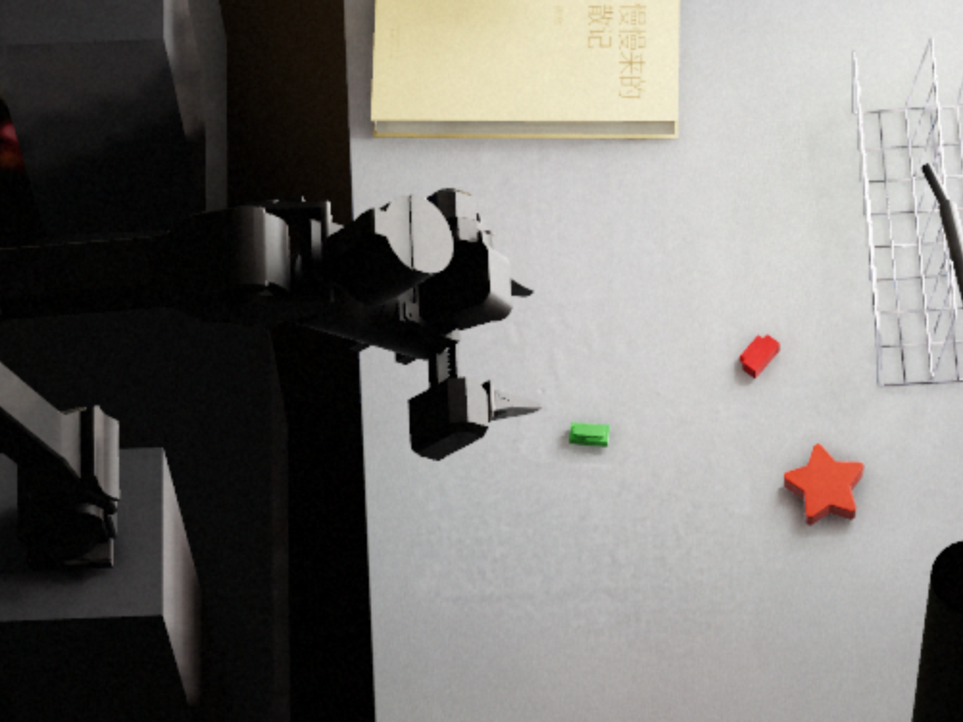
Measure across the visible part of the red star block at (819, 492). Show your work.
True size ≈ 5.7 cm
Endpoints: (814, 523), (828, 451)
Size in pixels = √((828 - 814)² + (523 - 451)²) = 73 px
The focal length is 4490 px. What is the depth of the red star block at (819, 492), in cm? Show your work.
Distance = focal length · true size / size in pixels = 4490 · 5.7 / 73 = 350.6 cm
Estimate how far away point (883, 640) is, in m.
3.382
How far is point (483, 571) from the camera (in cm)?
341.5
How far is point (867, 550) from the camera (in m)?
3.411
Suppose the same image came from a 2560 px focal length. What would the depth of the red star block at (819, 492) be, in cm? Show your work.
Distance = focal length · true size / size in pixels = 2560 · 5.7 / 73 = 199.9 cm
